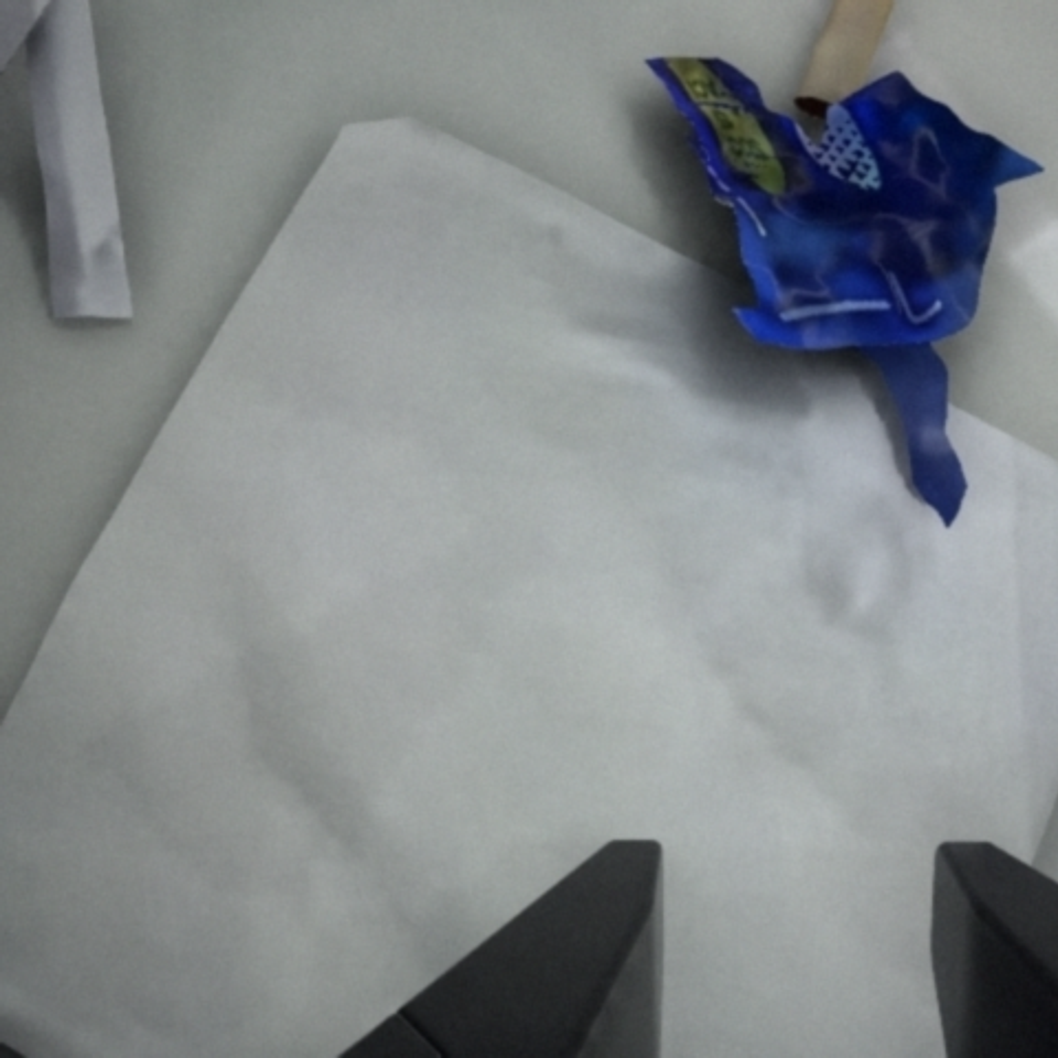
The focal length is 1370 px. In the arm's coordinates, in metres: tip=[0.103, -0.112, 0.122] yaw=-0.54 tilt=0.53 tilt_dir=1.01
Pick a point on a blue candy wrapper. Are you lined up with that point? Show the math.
Blue candy wrapper: at (915, 179)
Going straight down, the gripper lands at: (763, 914)
Offset right in the image ≈ 0.021 m
Offset up in the image ≈ 0.092 m
Image right, in the arm's axes = (cos(yaw), sin(yaw)) = (cos(-0.54), sin(-0.54)) = (0.858, -0.514)
Image up, in the arm's axes = (-sin(yaw), cos(yaw)) = (0.514, 0.858)
Move = offset right × image right + offset up × image up = 0.021 × (0.858, -0.514) + 0.092 × (0.514, 0.858) = (0.065, 0.068) m
New position = tip + move = (0.103, -0.112) + (0.065, 0.068) = (0.168, -0.044) m
Length of the move = √(0.065² + 0.068²) = 0.094 m
Lined up (within 0.02 m)? 0.094 ≥ 0.02, so no
